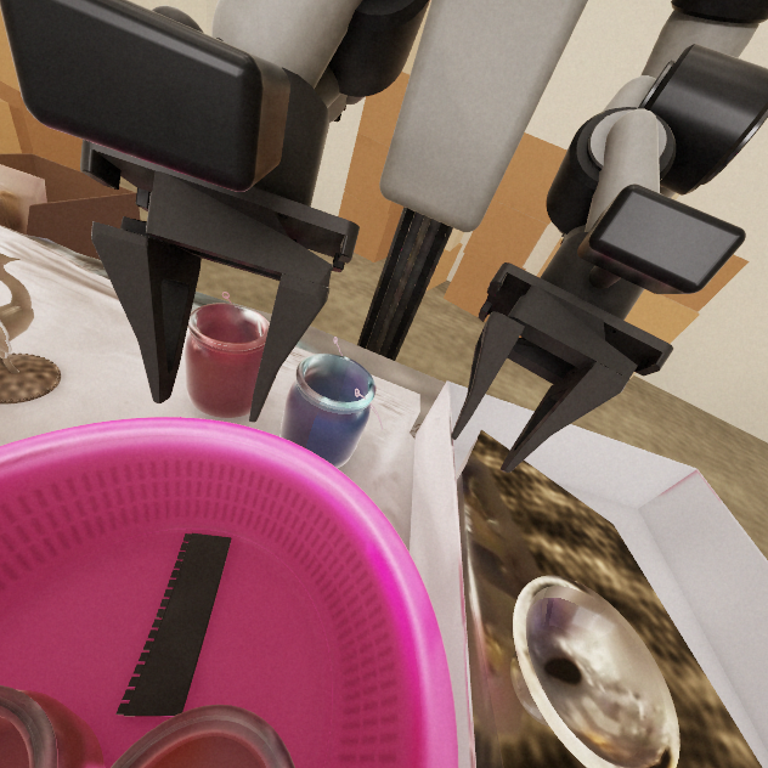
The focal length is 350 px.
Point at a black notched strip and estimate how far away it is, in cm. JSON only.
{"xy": [170, 693], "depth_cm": 20.4}
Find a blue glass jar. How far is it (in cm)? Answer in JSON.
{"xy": [327, 419], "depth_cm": 31.2}
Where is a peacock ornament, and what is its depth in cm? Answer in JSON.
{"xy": [29, 376], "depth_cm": 32.8}
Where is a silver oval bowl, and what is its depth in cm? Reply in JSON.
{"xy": [613, 735], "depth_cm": 17.3}
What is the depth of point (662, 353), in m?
0.183
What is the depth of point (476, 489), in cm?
31.0
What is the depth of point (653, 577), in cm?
39.7
